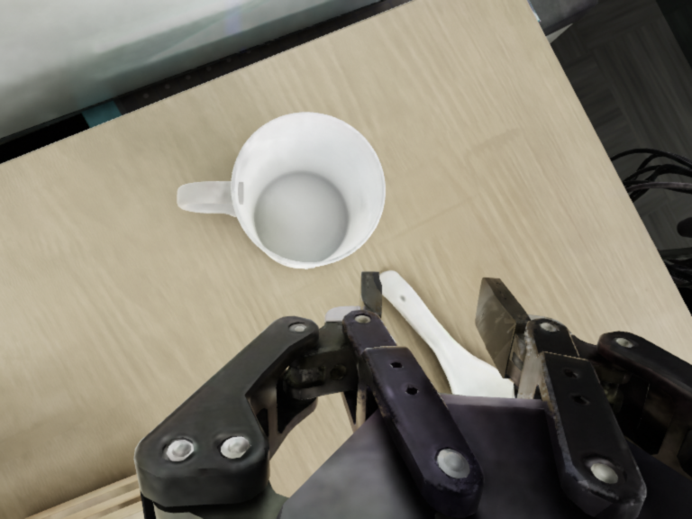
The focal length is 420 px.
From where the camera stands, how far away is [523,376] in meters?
0.115

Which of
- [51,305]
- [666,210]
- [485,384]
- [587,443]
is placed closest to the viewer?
[587,443]

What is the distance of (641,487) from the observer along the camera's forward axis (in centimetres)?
6.7

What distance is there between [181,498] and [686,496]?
0.088 metres

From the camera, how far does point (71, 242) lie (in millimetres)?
254

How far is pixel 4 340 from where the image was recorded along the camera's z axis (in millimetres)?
244

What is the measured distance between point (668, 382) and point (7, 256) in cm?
31.6

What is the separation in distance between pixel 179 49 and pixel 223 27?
0.042 meters

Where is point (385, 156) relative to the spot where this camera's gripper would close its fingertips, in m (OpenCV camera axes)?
(-0.005, -0.087, 0.123)

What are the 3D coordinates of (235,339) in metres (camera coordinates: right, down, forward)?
(-0.070, 0.051, 0.266)

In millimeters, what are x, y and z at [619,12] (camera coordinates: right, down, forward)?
(822, -743, 1258)

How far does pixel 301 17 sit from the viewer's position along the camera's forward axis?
15.53 inches

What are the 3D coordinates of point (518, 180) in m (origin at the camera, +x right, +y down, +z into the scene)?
(0.128, -0.058, 0.310)

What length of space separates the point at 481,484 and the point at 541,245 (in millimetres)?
275

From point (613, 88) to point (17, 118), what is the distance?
143.1cm

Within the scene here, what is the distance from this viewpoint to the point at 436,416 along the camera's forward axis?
7.9cm

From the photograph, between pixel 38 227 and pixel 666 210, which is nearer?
pixel 38 227

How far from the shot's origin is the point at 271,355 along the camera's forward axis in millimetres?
104

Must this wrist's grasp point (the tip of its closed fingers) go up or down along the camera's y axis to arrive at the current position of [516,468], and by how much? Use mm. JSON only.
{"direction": "down", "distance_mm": 24}

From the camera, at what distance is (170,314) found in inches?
10.25

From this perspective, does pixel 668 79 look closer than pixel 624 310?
No

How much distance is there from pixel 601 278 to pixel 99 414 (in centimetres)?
35.3

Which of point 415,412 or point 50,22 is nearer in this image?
point 415,412

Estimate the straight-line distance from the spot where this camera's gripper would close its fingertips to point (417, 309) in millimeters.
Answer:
108

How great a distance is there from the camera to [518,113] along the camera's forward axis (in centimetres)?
31.5

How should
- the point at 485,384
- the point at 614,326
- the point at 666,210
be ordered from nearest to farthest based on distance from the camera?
the point at 485,384 → the point at 614,326 → the point at 666,210

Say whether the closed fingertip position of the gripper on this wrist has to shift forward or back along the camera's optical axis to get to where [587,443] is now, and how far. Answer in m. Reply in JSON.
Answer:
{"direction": "back", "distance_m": 0.096}
